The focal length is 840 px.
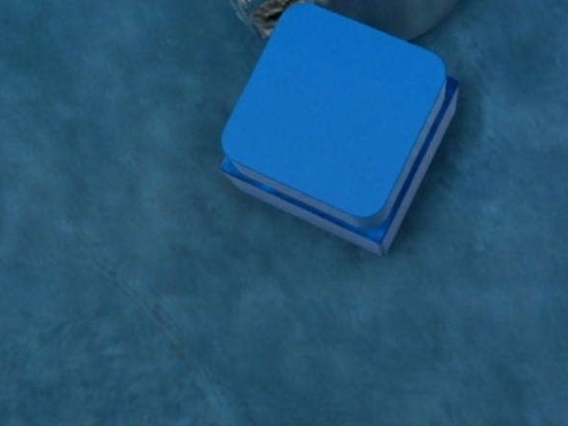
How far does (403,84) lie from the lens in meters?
0.270

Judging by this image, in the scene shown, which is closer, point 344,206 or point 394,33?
point 344,206

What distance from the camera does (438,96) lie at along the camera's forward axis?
0.267 m

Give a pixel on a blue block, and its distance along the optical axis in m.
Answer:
(330, 80), 0.274 m

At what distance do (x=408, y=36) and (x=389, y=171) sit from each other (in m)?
0.082

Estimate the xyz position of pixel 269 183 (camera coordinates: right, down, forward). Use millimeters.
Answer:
(-5, -10, 283)

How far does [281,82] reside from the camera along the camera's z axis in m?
0.276

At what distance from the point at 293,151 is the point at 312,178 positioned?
0.011 m

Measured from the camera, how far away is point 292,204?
0.960 feet

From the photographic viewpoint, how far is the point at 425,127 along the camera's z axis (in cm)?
27.3

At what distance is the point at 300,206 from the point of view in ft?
0.950

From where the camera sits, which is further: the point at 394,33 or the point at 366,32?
the point at 394,33

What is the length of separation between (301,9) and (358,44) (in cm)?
2.3

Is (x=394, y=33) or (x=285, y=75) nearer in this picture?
(x=285, y=75)

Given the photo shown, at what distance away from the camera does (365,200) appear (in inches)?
10.42

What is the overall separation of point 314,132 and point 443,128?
0.060 meters

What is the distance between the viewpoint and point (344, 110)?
271 millimetres

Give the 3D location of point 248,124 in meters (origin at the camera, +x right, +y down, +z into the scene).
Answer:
(-0.012, -0.029, 0.275)
